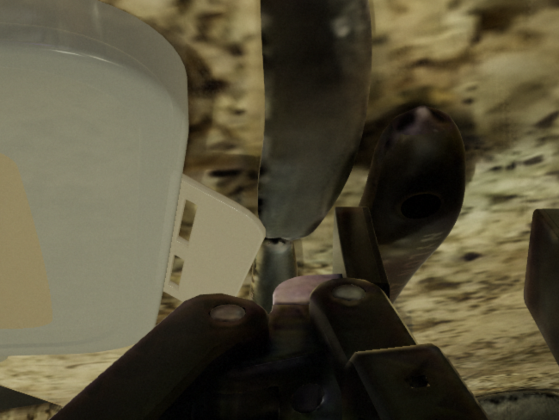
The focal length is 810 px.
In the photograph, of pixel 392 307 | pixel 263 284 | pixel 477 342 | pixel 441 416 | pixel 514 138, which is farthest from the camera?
pixel 477 342

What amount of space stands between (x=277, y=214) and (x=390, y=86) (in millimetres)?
52

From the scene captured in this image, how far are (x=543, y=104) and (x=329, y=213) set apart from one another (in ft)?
0.203

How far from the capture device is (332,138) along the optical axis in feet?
0.537

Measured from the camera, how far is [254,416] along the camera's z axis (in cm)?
12.0

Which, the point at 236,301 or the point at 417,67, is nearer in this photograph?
the point at 236,301

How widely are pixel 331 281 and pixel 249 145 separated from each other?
0.053 m

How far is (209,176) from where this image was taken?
0.182 m

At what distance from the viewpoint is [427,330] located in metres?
0.319

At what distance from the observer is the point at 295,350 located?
0.386 feet

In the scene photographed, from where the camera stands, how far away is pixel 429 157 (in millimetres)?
160

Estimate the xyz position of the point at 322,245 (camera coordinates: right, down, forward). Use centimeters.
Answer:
(1.2, 1.0, 22.6)

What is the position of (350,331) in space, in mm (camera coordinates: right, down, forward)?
(10, 17, 111)

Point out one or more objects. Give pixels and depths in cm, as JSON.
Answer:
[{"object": "dark brown spoon", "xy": [405, 178], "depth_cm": 16.3}]

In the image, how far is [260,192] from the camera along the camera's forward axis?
18.3cm

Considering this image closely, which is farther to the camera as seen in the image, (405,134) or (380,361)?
(405,134)

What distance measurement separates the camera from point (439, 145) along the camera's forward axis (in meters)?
0.158

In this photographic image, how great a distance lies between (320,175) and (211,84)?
39 mm
